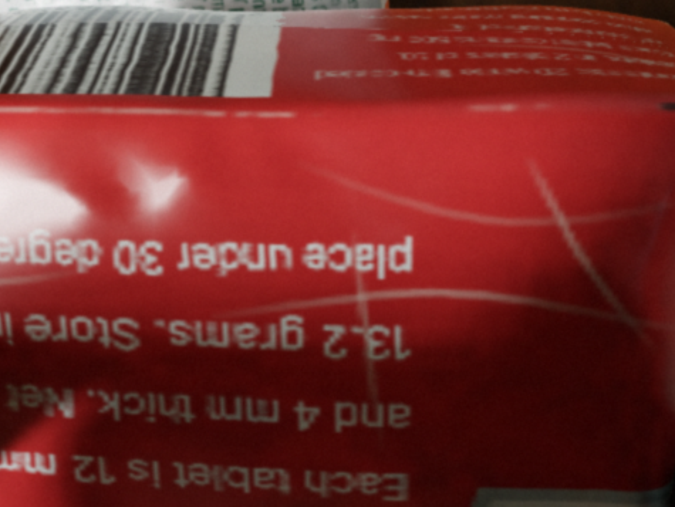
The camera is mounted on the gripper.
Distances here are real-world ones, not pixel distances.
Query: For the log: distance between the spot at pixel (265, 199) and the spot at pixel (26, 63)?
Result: Estimated: 2.3 centimeters.
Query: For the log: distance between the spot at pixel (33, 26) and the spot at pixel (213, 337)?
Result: Estimated: 3.1 centimeters.
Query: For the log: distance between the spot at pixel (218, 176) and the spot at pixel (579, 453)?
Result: Estimated: 3.3 centimeters.
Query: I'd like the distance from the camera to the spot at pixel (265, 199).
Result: The camera is 7.3 centimeters from the spot at pixel (265, 199).
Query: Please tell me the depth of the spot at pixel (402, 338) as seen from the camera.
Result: I'd estimate 7.5 centimeters.
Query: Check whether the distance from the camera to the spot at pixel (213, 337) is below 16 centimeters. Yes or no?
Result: yes
